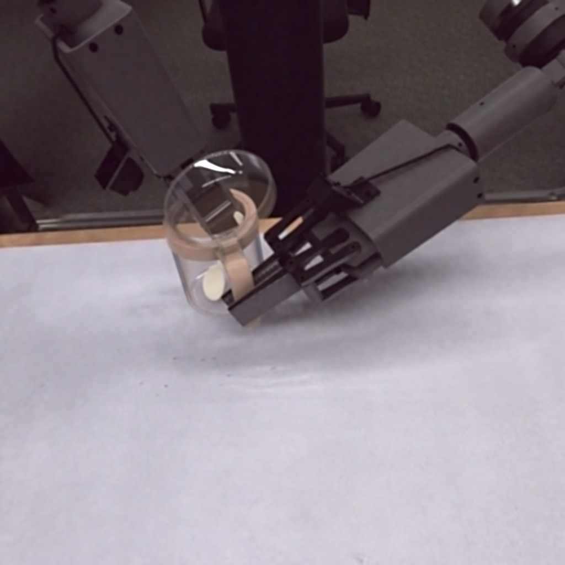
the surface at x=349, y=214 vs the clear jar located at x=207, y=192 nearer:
The clear jar located at x=207, y=192.
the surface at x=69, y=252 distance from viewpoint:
0.56 meters.
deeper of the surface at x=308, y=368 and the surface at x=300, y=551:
The surface at x=308, y=368.
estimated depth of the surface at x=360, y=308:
0.47 meters.
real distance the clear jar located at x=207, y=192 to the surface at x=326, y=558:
0.25 meters.
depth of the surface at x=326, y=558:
0.33 meters.
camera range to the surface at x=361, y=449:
0.38 meters.
